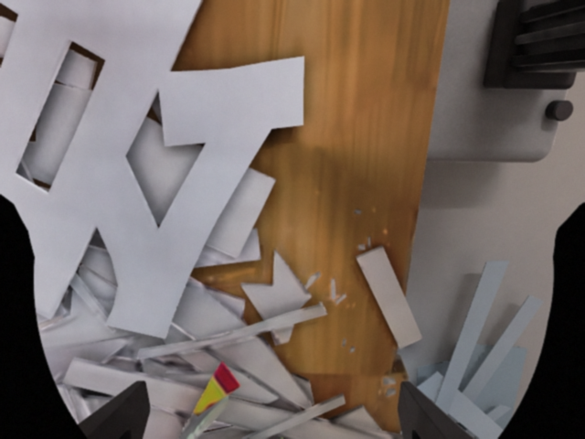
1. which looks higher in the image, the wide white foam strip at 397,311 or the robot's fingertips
the wide white foam strip at 397,311
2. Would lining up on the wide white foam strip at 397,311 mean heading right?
yep
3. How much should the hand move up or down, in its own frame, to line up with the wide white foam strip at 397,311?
down by 6 centimetres
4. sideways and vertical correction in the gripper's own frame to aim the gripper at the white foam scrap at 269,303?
left by 1 centimetre, down by 5 centimetres
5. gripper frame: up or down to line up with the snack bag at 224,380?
down
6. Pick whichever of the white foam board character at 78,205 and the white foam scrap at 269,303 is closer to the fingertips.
the white foam scrap
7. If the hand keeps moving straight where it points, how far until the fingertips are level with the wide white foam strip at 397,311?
13 centimetres
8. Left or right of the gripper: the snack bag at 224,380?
left
